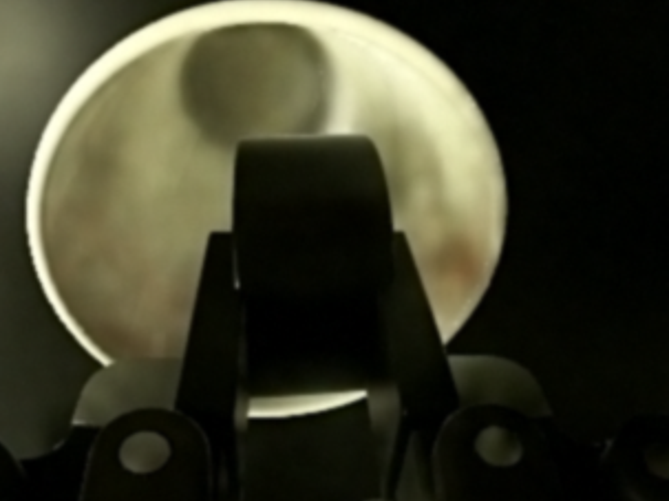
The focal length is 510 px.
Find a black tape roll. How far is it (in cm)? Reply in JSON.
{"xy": [285, 261], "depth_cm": 6.9}
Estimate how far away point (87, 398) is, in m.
0.05
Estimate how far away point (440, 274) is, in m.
0.10
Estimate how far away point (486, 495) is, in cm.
3.8
